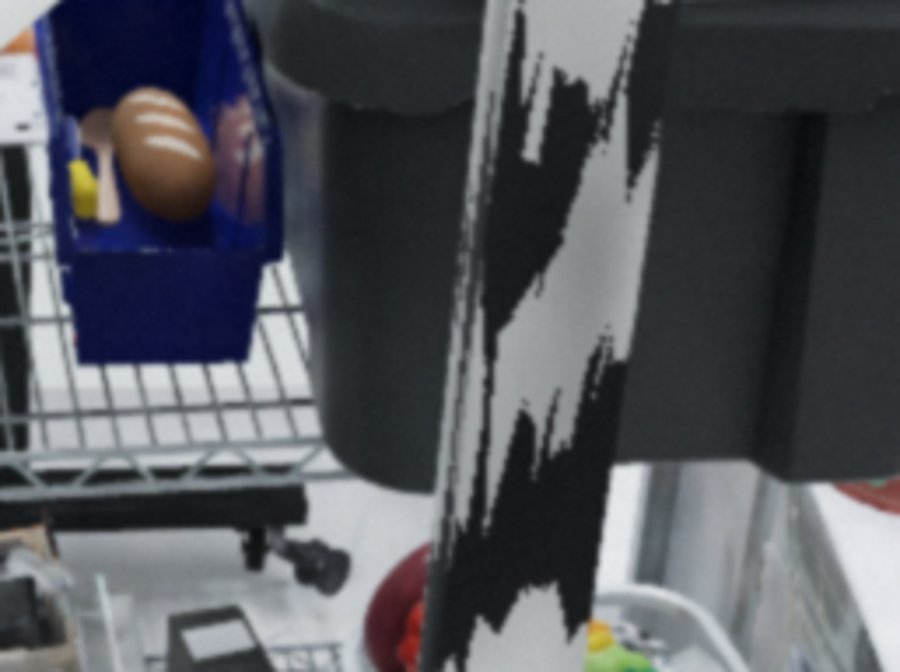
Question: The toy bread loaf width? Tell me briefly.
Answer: Something like 0.06 metres.

